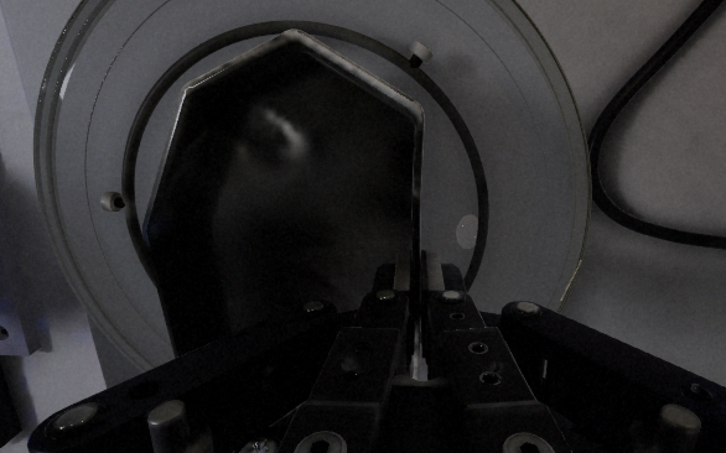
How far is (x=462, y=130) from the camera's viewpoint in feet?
0.58

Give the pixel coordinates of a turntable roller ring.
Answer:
[183,66]

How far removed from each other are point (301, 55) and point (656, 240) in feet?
0.65

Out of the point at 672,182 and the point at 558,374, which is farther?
the point at 672,182

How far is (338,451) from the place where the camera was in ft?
0.16

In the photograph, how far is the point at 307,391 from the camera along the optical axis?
0.340ft

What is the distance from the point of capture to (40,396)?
0.48m

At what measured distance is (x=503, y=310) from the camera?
0.10m

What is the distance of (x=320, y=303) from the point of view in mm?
103

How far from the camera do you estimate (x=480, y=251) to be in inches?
7.54

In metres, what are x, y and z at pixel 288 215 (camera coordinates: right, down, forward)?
(-0.026, -0.004, 0.158)

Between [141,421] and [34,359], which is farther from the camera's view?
[34,359]

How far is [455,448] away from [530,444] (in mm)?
15

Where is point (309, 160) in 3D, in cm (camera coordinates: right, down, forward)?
(-1.7, -2.4, 15.0)

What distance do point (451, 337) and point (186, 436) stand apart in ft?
0.16

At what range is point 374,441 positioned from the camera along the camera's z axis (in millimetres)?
55

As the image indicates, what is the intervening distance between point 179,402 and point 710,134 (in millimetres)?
240

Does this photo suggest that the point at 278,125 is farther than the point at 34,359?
No
